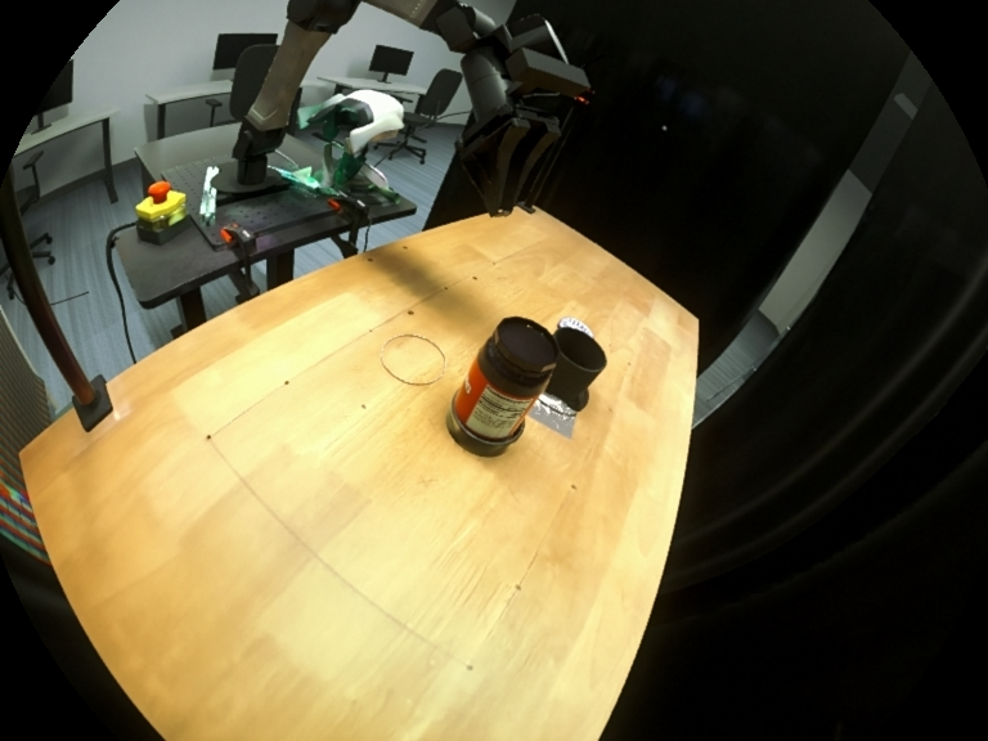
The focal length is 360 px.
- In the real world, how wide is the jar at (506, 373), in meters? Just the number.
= 0.069
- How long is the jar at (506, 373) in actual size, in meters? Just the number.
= 0.125
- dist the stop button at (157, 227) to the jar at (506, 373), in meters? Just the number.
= 0.599
